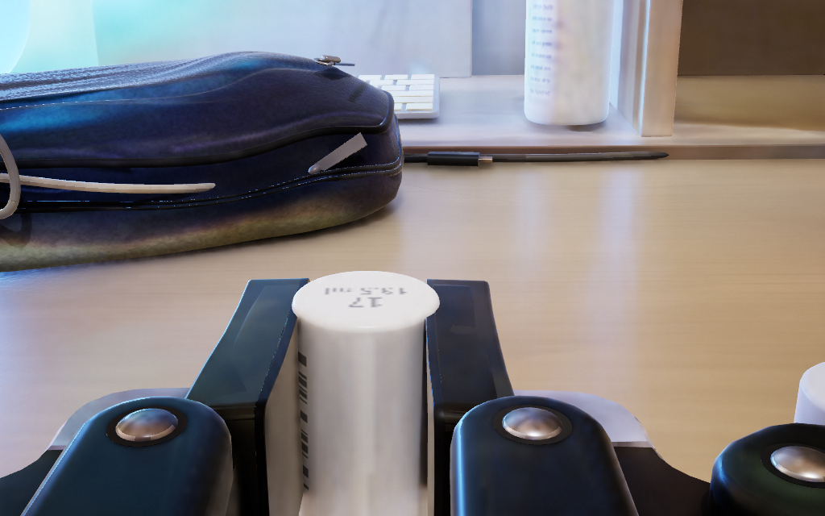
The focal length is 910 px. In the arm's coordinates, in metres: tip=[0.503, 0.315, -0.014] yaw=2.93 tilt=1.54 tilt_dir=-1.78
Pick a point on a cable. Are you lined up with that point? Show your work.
Cable: pixel (13, 176)
Going straight down, the gripper lands at: (372, 462)
Error right in the picture ~ -0.134 m
Error up in the picture ~ 0.204 m
Picture right, in the arm's axes = (cos(yaw), sin(yaw)) = (cos(2.93), sin(2.93)) = (-0.978, 0.210)
Picture up, in the arm's axes = (-sin(yaw), cos(yaw)) = (-0.210, -0.978)
Move = error right * picture right + error up * picture up = -0.134 * (-0.978, 0.210) + 0.204 * (-0.210, -0.978) = (0.088, -0.228) m
Target = tip + move = (0.503, 0.315) + (0.088, -0.228) = (0.591, 0.087) m
Distance to move = sqrt(0.088**2 + (-0.228)**2) = 0.244 m
Lined up (within 0.02 m)? 0.244 >= 0.02, so no
